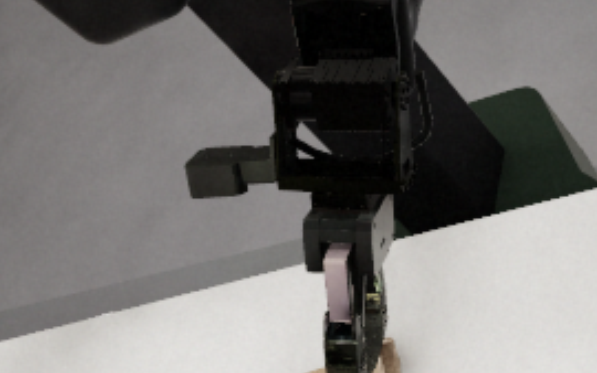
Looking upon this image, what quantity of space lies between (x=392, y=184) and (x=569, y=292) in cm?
24.3

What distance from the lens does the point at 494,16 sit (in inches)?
103.76

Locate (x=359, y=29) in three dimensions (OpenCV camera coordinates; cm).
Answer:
(4.6, -11.7, 78.9)

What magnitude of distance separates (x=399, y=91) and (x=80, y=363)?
76.2 centimetres

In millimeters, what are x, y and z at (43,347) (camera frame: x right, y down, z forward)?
(-347, 220, 1455)

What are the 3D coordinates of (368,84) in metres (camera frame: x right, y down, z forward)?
(0.050, -0.073, 0.757)

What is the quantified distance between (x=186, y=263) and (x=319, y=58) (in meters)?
2.09

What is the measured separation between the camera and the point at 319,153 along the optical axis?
0.82 metres

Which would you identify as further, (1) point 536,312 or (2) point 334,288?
(1) point 536,312

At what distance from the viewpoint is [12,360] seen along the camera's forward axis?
4.877 feet

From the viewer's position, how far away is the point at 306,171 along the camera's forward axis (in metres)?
0.84

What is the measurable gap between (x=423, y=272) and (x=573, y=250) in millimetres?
169

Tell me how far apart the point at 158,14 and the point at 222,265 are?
1.53 metres

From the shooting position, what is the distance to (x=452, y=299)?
1.02m

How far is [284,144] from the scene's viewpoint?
0.81 m

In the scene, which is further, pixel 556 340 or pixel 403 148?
pixel 556 340

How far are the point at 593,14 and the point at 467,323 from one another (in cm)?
159.6

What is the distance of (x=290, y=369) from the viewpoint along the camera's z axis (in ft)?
3.62

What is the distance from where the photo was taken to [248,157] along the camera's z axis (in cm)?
82.1

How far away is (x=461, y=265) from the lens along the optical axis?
40.76 inches

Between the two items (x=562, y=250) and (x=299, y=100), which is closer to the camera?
(x=299, y=100)
